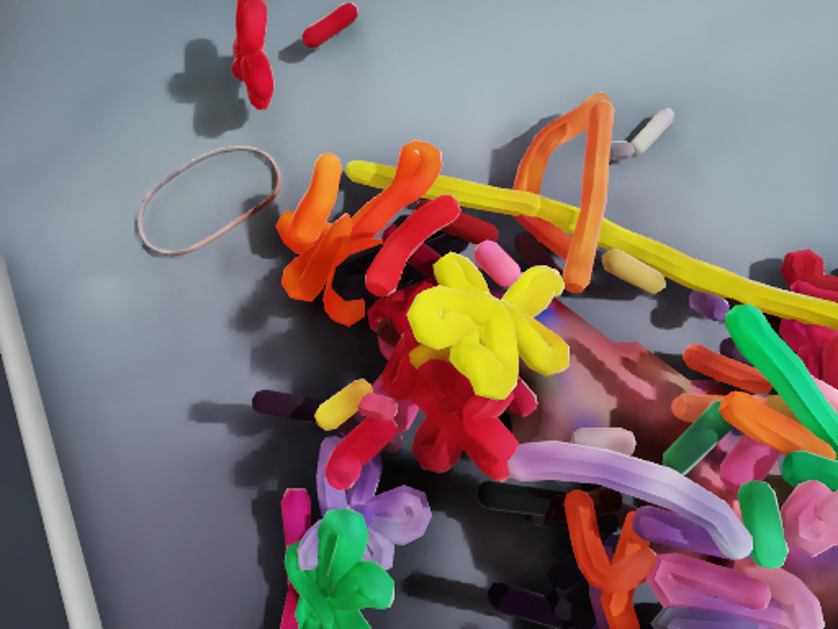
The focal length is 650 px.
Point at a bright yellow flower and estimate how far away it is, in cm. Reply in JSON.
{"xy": [483, 333], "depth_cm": 13.9}
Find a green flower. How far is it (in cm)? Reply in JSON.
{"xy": [339, 606], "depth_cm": 15.3}
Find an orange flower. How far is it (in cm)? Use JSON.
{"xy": [346, 233], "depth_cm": 18.3}
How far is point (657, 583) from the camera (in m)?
0.135
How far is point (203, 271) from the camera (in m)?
0.200
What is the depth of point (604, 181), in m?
0.168
